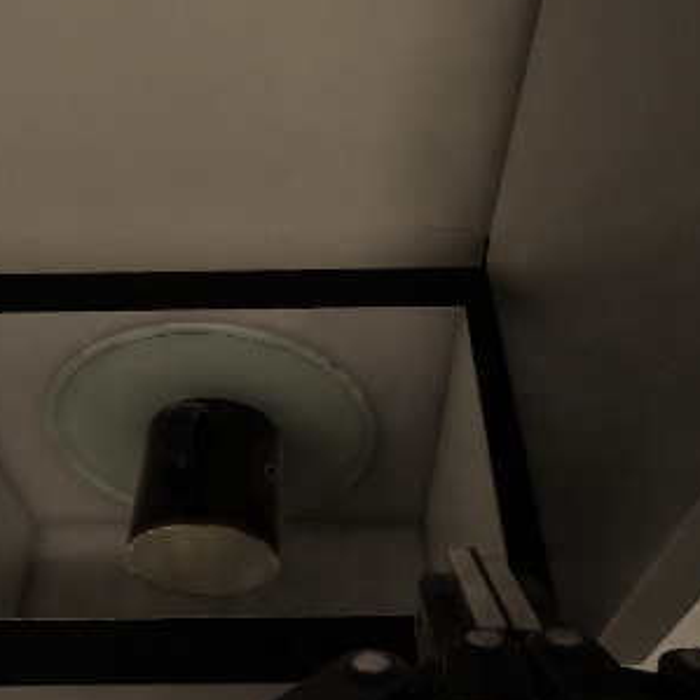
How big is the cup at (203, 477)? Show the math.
True span ≈ 12.4 cm
Edges: (201, 596), (205, 398)
Span in the image = √((205 - 201)² + (596 - 398)²) = 198 px
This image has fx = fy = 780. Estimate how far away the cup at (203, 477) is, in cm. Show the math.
Depth = focal length · true span / span in the image = 780 · 12.4 / 198 = 48.8 cm
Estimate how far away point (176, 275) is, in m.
0.44
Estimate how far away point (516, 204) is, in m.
0.37
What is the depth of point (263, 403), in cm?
48.3
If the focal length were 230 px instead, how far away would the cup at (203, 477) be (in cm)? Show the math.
Depth = focal length · true span / span in the image = 230 · 12.4 / 198 = 14.4 cm
